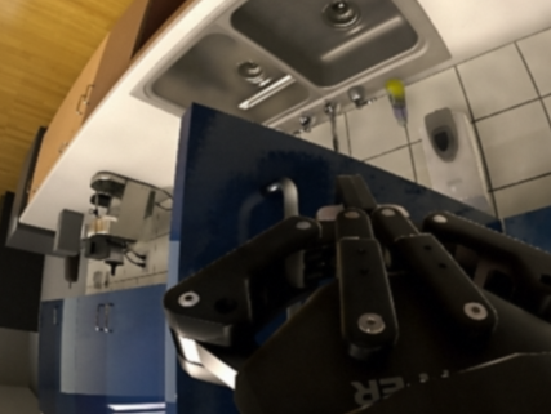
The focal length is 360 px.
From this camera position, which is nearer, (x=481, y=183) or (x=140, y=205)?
(x=481, y=183)

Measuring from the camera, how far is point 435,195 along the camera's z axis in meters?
0.349

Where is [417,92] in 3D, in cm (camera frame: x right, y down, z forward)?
(43.0, -34.7, 101.0)

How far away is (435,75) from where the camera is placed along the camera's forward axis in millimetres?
976

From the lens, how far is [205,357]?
0.085 metres

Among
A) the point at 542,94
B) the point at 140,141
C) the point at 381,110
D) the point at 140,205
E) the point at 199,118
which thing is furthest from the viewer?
the point at 140,205

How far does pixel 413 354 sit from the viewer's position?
70 millimetres

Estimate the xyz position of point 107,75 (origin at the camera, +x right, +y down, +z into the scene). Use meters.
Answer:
(-0.694, -0.546, 1.334)

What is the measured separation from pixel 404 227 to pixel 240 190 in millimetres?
119

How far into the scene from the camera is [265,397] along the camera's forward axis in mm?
64

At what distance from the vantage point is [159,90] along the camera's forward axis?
3.584ft

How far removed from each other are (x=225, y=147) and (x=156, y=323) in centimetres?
93.7

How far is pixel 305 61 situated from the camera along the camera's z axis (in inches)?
41.45

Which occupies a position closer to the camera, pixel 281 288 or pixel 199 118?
pixel 281 288

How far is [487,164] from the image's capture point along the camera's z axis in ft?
2.686

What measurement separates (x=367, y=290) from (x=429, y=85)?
107.5 cm

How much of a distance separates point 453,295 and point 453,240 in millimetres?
40
